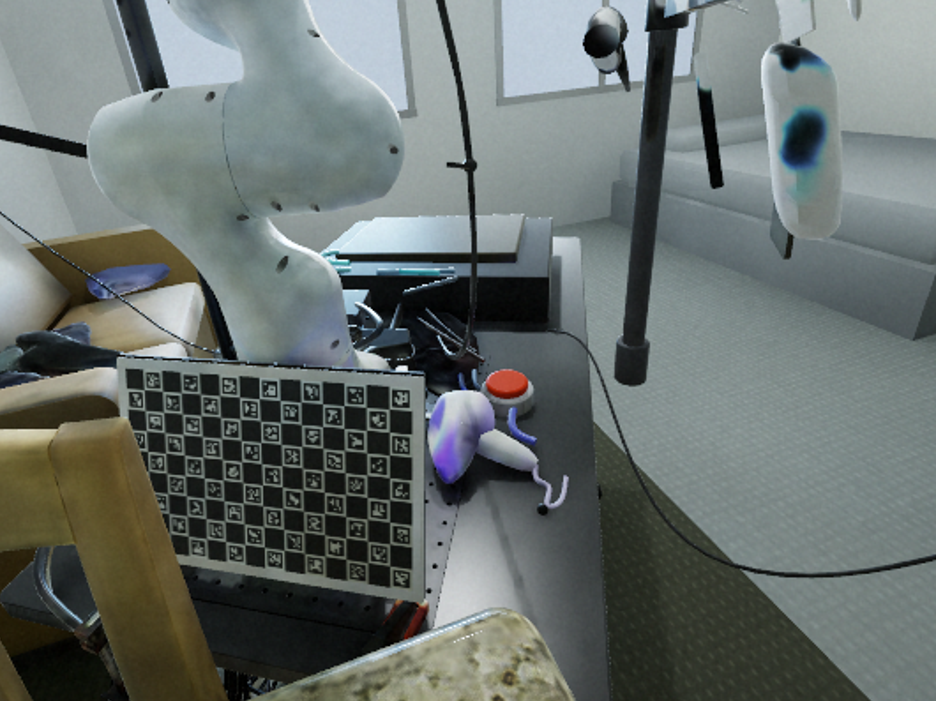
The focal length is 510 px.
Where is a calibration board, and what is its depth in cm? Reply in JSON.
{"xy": [325, 514], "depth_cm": 44.9}
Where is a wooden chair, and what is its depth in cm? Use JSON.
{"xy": [108, 481], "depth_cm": 26.3}
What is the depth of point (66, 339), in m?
1.541
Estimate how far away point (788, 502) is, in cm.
140.8
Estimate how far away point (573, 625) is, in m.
0.426
